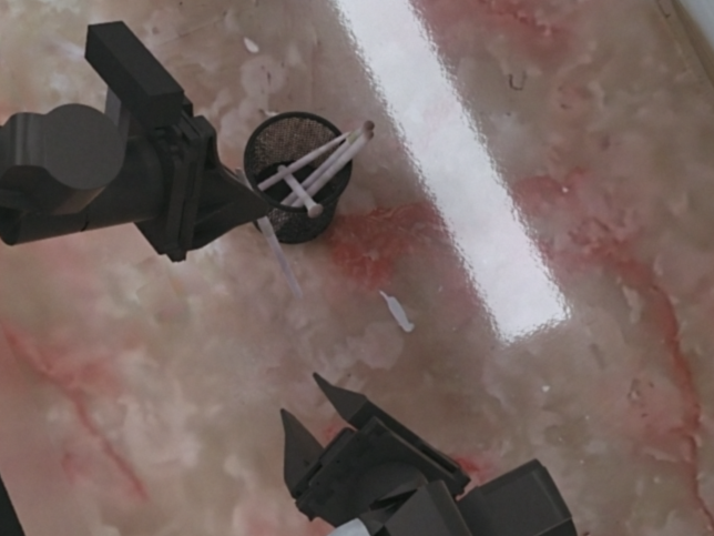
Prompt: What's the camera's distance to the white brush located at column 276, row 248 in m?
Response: 1.33 m

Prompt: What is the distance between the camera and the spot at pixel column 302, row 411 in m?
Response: 1.49 m

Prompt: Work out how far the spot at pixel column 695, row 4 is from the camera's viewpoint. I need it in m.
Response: 1.58 m

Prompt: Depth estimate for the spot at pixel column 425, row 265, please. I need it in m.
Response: 1.54 m

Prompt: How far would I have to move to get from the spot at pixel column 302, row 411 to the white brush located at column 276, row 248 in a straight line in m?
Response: 0.21 m

